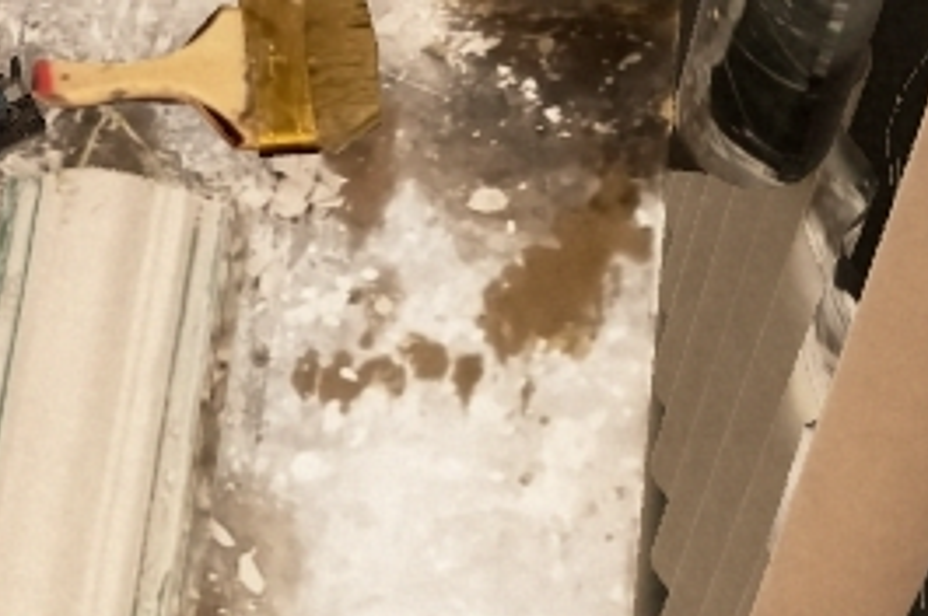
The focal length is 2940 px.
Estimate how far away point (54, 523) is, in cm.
146.2
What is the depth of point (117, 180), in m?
1.535
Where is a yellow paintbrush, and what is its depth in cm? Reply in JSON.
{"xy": [292, 82], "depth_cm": 157.5}
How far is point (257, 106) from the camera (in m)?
1.569
